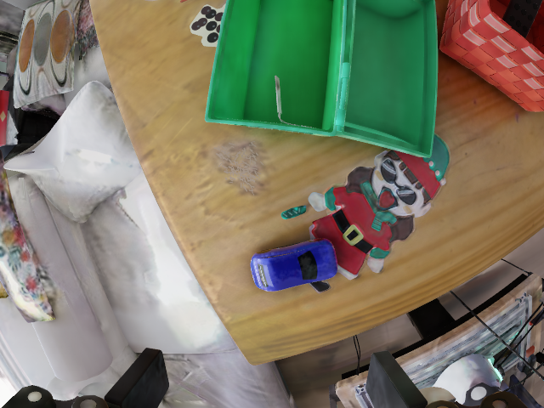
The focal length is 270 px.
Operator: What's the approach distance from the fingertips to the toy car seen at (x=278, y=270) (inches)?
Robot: 4 in
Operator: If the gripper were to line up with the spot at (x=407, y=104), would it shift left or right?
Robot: right
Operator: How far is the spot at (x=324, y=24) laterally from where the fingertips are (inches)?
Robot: 2 in right
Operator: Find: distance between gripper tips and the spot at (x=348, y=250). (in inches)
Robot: 5 in
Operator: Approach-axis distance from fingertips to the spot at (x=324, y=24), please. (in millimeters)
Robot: 81 mm
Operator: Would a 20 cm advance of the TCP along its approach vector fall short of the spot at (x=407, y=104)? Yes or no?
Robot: no
